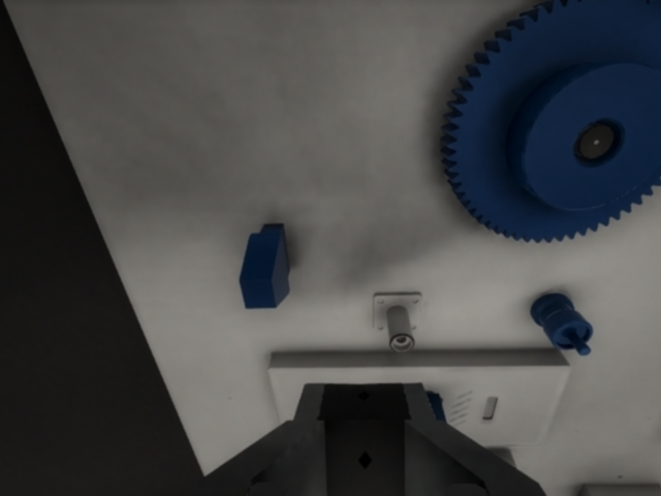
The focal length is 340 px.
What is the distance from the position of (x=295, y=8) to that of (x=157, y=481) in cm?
25.1

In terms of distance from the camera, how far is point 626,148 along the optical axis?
0.074m

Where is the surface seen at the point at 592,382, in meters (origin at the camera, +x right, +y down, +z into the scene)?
(0.111, 0.057, 0.137)

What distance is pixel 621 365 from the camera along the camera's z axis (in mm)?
131

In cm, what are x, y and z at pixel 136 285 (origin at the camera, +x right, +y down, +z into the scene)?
(-7.1, 1.4, 12.8)

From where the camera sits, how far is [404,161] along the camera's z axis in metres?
0.099

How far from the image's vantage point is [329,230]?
112 millimetres

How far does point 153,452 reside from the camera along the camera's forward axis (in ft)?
0.630

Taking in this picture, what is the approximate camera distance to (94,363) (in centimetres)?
16.1

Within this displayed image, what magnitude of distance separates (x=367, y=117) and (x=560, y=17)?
0.048 metres

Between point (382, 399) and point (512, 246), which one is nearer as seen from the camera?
point (382, 399)

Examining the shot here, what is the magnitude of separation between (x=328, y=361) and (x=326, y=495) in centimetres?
6.4

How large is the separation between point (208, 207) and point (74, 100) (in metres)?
0.045

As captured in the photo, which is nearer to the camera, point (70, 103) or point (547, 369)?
point (70, 103)

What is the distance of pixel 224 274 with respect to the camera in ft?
0.404

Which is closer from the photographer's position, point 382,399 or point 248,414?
point 382,399

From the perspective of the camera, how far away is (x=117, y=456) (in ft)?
0.643
